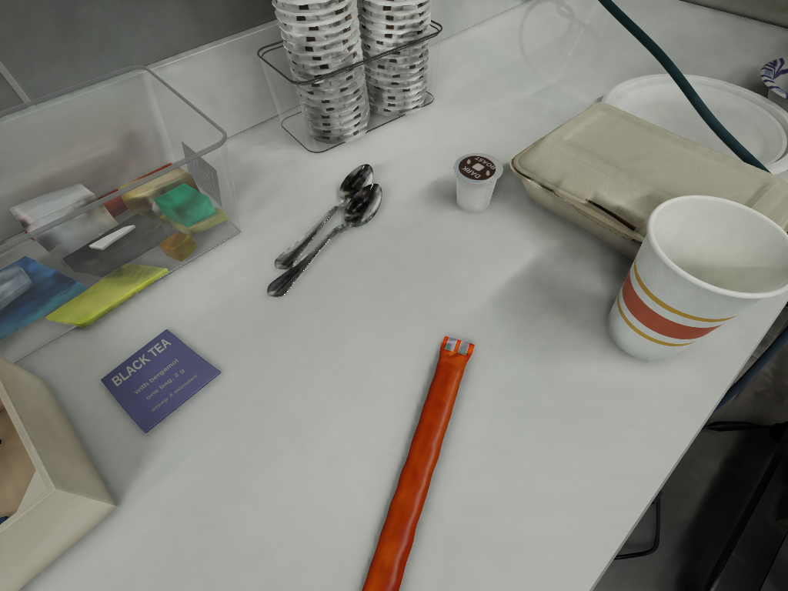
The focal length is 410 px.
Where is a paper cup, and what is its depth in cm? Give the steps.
Pixel: (740, 253)
Edges: (655, 208), (721, 325)
Size in the image = √((721 - 655)² + (325 - 208)²) = 134 px
Real size ≈ 9.0 cm
Distance = focal length × real size / size in the image = 410 × 9.0 / 134 = 27.5 cm
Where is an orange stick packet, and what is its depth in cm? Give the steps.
Pixel: (411, 499)
Edges: (404, 463), (433, 472)
Size in the image = √((433 - 404)² + (472 - 463)²) = 30 px
Real size ≈ 2.1 cm
Distance = focal length × real size / size in the image = 410 × 2.1 / 30 = 28.7 cm
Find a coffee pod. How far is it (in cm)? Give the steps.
Pixel: (486, 171)
Edges: (478, 153), (478, 210)
Size in the image = 210 - 153 = 57 px
Real size ≈ 6.0 cm
Distance = focal length × real size / size in the image = 410 × 6.0 / 57 = 43.2 cm
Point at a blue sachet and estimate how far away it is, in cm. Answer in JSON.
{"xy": [168, 373], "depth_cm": 34.3}
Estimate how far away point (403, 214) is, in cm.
45.2
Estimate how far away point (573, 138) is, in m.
0.40
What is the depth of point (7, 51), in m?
0.37
